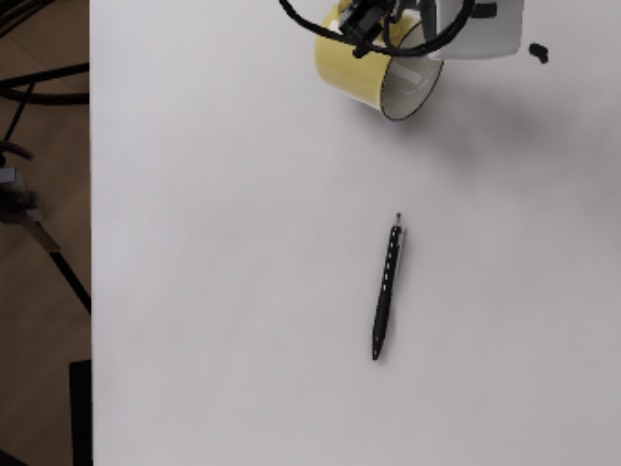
### How far back from the lens is point (201,211) in inches?
38.2 inches

### Any idea how far the black pen @ (378,331) is from point (201,211) in inches?
8.0 inches

### Which is the far one, point (307,44) or point (607,434)?
point (307,44)

### Point (495,293) and point (265,441): distance in inches?
9.3 inches

### what is distance between point (307,44) and point (304,194)
Report lengths in inches.
6.4 inches

### What's the range from the camera to point (459,448) in inches?
34.1 inches

